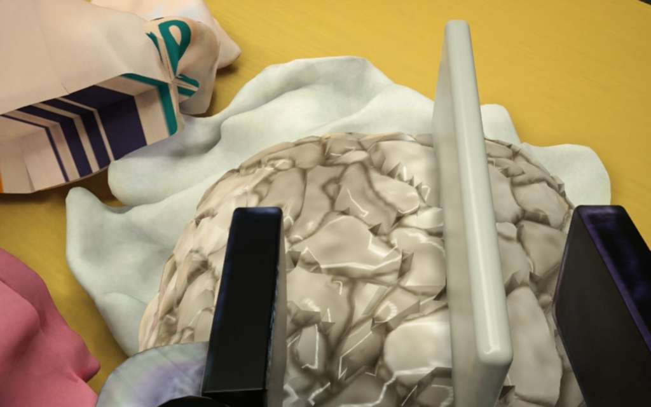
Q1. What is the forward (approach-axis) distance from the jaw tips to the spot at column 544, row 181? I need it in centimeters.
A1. 6.8 cm.

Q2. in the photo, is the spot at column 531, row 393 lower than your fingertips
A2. Yes.

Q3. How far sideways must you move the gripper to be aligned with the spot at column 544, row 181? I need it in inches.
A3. Right by 1.6 in.

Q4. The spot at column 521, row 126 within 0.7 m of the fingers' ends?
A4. Yes.

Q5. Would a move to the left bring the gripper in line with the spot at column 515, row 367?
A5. No.

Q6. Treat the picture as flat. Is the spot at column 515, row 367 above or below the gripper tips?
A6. Below.

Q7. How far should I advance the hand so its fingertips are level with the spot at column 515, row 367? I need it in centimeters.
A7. 1.2 cm.

